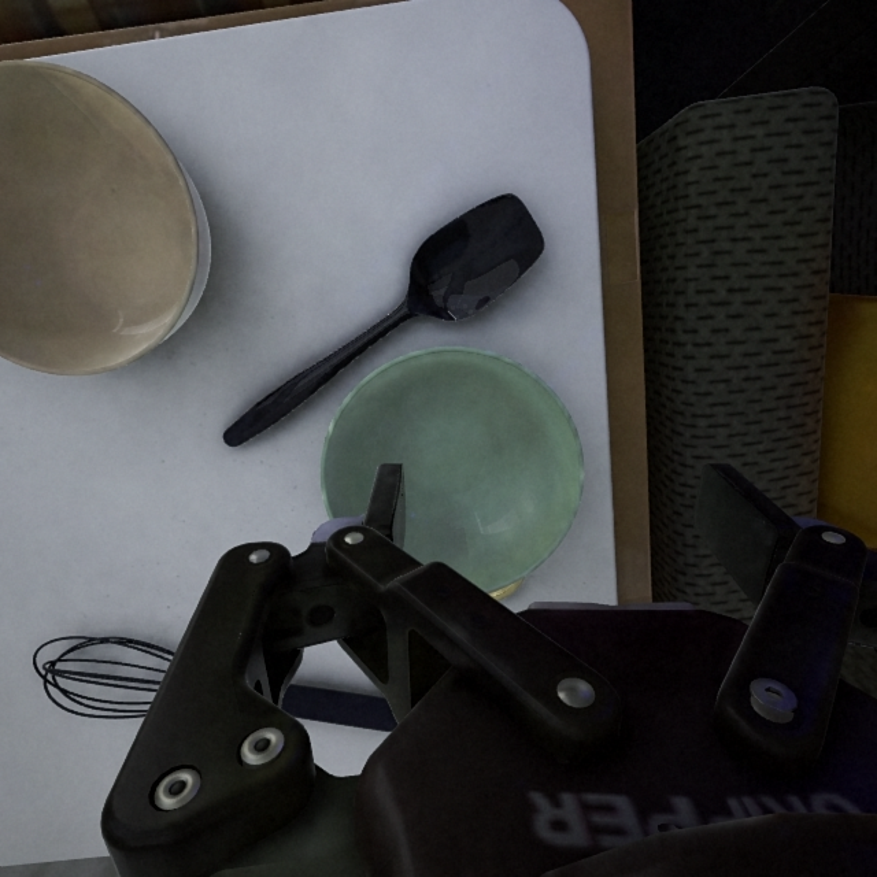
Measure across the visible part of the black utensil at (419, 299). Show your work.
Physical size ≈ 24.6 cm
Edge pixels: (227, 444), (531, 216)
Apparent size = √((531 − 227)² + (444 − 216)²) = 380 px
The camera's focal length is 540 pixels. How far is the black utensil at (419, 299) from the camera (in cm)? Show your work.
Depth = focal length × physical size ÷ apparent size = 540 × 24.6 ÷ 380 = 35.0 cm
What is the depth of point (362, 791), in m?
0.068
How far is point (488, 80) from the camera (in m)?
0.320
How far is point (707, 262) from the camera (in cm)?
40.3
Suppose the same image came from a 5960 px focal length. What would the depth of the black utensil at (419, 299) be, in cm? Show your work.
Depth = focal length × physical size ÷ apparent size = 5960 × 24.6 ÷ 380 = 385.8 cm
